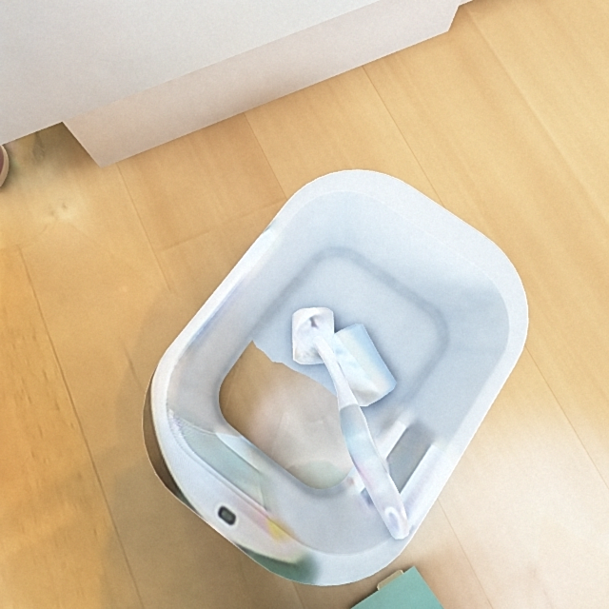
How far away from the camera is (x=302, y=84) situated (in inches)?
23.67

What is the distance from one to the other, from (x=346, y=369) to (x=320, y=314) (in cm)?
6.9

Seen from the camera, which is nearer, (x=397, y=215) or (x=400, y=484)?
(x=400, y=484)

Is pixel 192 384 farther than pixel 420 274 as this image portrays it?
No

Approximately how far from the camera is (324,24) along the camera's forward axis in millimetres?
520

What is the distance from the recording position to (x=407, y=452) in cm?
44.3

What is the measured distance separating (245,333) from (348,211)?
0.607ft

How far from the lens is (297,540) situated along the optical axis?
0.381 metres

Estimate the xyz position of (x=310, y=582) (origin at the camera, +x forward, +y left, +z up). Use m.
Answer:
(0.374, -0.005, -0.238)

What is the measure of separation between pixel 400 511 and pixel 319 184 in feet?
1.052

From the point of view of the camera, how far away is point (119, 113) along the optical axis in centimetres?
50.6

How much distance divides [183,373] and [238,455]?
0.357 ft

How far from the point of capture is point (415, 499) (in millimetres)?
388

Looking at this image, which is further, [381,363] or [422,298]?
[422,298]

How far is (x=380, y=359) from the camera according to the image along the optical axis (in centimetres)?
49.6

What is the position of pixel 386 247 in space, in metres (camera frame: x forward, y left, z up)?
(0.504, -0.095, 0.065)

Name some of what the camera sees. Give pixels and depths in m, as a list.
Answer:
- dish brush (388, 499): 0.376 m

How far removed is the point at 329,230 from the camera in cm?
51.4
